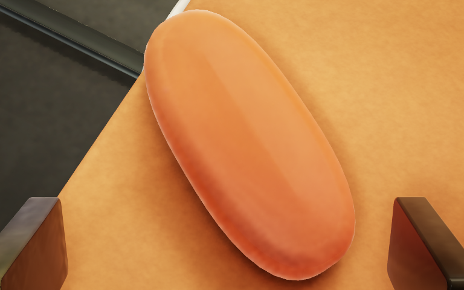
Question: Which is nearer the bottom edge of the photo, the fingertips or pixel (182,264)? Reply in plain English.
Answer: Pixel (182,264) is nearer the bottom of the photo than the fingertips.

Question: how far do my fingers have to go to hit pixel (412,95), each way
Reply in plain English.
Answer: Reaching pixel (412,95) means the fingers travel 60 mm right, 22 mm up and 45 mm forward.

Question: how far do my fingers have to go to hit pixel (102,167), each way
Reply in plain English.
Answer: Reaching pixel (102,167) means the fingers travel 38 mm left, 5 mm up and 24 mm forward.

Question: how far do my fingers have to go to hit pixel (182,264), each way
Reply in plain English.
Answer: Reaching pixel (182,264) means the fingers travel 13 mm left, 18 mm down and 6 mm forward.

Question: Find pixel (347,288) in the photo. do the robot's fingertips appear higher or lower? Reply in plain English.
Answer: The robot's fingertips are higher in the photo.

